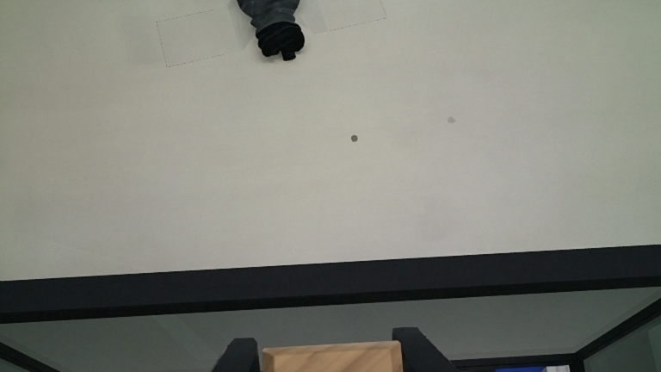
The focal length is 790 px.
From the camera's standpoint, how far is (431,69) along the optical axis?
1.381 ft

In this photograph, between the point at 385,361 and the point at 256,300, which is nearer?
the point at 385,361

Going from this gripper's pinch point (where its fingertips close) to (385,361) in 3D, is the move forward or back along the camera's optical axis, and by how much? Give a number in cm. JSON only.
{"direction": "back", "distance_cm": 3.7}

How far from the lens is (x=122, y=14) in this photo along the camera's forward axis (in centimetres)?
43.1

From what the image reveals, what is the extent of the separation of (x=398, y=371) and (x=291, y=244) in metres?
0.291

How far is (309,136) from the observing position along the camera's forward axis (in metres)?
0.402

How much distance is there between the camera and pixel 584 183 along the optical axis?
0.395 meters

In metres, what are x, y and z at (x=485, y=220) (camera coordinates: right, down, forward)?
(0.076, 0.017, 0.385)

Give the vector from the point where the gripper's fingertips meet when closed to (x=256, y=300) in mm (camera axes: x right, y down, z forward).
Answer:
(-13, -12, 12)

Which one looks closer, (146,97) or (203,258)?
(203,258)

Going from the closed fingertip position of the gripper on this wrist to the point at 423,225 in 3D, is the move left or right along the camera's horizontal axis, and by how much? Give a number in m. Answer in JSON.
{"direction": "right", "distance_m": 0.045}

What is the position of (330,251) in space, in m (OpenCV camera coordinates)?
(0.000, 0.031, 0.377)

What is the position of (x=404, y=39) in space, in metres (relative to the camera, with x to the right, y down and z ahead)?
(0.040, -0.079, 0.428)

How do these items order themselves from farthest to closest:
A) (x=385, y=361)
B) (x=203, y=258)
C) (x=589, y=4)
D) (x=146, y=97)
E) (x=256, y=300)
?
(x=589, y=4) → (x=146, y=97) → (x=203, y=258) → (x=256, y=300) → (x=385, y=361)

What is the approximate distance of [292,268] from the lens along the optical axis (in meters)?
0.137

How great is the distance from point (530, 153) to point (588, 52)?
0.073 metres

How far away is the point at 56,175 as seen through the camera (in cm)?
39.0

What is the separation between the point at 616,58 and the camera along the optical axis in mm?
427

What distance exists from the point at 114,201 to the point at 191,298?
26.2cm

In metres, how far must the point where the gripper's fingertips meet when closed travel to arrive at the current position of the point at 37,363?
0.093

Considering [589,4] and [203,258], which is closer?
[203,258]

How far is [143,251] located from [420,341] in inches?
11.04

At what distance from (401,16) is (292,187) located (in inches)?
4.67

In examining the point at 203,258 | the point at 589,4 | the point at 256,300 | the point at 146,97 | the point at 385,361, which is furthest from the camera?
the point at 589,4

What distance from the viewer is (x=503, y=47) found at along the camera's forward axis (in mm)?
428

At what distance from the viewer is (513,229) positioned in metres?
0.384

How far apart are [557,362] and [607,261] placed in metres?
0.089
